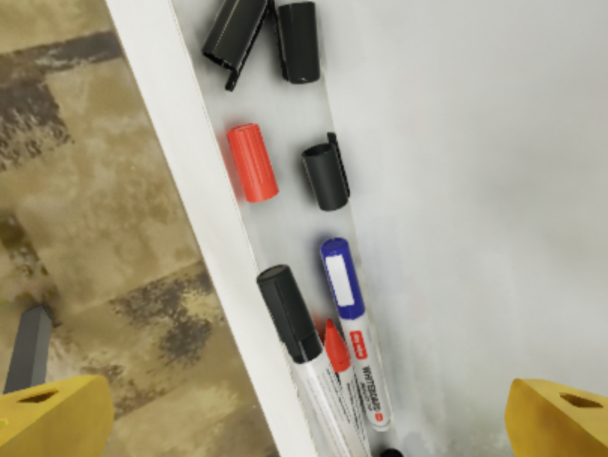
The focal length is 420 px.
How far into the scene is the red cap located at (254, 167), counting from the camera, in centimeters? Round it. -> 18 cm
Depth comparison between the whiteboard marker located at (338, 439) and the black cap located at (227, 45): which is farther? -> the whiteboard marker
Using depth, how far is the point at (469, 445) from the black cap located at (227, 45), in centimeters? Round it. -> 22 cm
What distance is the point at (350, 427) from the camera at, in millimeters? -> 192 mm
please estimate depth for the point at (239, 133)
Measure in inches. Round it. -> 7 in
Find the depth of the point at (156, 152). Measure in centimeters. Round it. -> 95 cm
